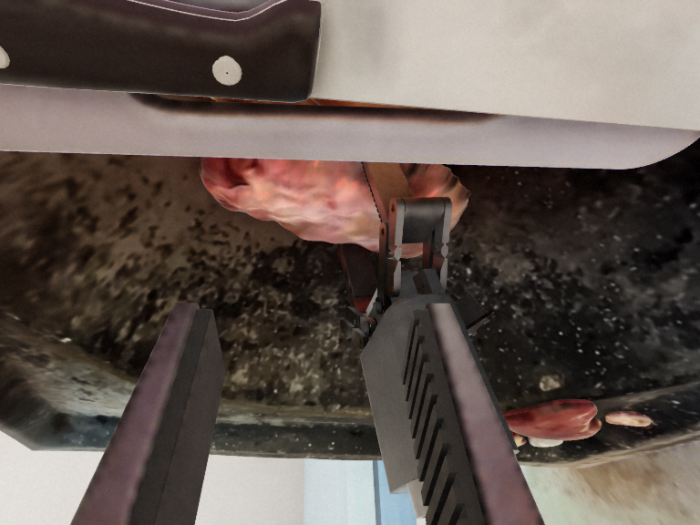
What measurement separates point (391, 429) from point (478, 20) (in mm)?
203

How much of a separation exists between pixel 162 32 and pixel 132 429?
0.069m

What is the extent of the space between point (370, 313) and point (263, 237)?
0.398 feet

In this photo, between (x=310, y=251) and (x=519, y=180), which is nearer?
(x=519, y=180)

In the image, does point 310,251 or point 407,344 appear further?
point 310,251

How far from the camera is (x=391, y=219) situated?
239 mm

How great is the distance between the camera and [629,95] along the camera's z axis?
0.351 feet

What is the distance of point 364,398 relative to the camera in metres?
0.384

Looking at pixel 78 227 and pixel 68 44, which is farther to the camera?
pixel 78 227

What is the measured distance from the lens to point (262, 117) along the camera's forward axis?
11.4 centimetres

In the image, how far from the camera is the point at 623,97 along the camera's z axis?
108mm

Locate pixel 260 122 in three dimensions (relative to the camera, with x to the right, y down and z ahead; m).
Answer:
(-0.023, -0.036, 0.115)

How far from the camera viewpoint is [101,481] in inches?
2.29

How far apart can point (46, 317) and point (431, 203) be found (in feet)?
0.735

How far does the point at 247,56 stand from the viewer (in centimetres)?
8.5

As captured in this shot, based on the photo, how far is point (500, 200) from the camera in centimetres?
36.5

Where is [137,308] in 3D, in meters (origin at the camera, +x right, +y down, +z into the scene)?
(-0.147, 0.032, 0.302)
